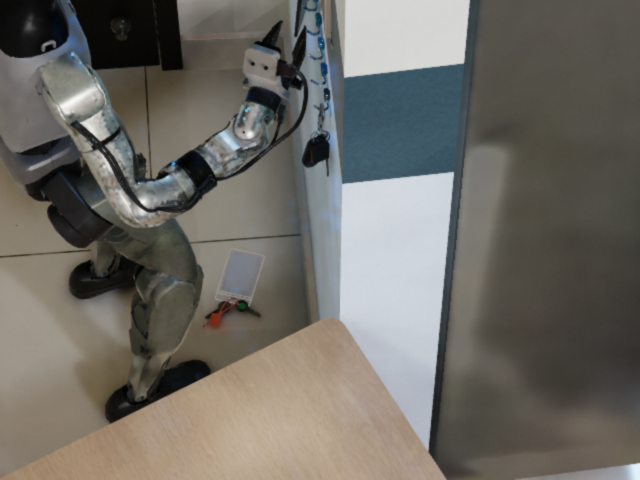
Measured in 3D, the distance from the rectangular card pouch at (234,275) to the keys at (226,308) is 0.07 m.
The distance from the camera to the rectangular card pouch at (234,275) comes out to 4.12 m.
Of the point at (414,186) and the keys at (226,308), the one farther from the camera is the keys at (226,308).
A straight line from the point at (229,312) to the point at (446,132) would be 1.31 m long.
The distance from the camera to the point at (446,132) comes out to 2.84 m.
In camera coordinates, the point at (564,250) has a depth of 3.23 m.
